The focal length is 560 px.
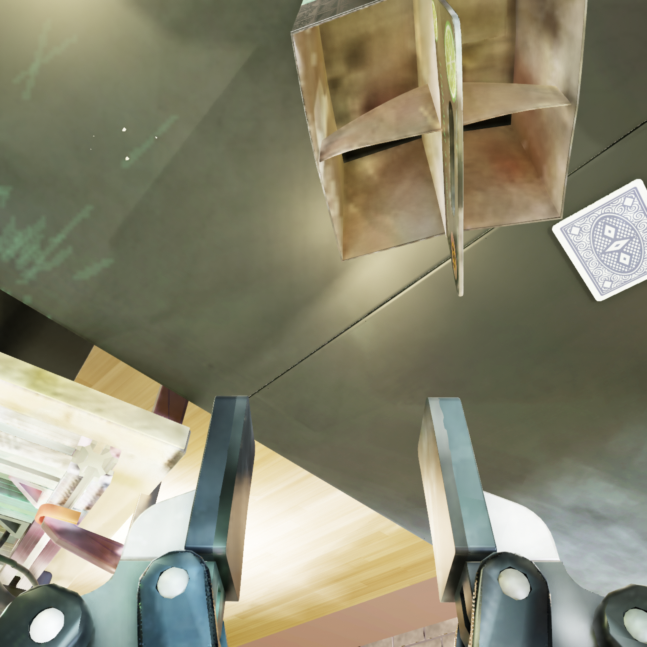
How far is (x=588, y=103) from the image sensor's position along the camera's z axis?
0.343 m

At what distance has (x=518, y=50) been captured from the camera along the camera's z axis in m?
0.315

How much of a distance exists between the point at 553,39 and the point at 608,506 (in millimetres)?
569

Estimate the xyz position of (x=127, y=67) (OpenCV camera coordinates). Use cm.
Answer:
(-11.8, -15.4, 33.5)

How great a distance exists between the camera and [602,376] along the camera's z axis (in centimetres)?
50.3

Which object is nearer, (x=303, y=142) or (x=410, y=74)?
(x=410, y=74)

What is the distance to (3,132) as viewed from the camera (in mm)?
364

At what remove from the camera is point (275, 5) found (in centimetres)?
31.1

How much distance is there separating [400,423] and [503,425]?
102mm

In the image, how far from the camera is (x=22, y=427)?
474mm

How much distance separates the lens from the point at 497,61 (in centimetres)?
32.6

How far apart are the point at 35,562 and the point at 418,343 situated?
0.467 meters

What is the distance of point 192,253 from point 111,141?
96 mm

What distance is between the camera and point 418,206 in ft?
0.985

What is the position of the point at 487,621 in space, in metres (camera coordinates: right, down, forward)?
(0.026, 0.046, 0.086)

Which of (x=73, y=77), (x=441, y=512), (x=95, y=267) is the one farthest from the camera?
(x=95, y=267)

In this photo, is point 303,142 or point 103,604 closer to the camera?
point 103,604
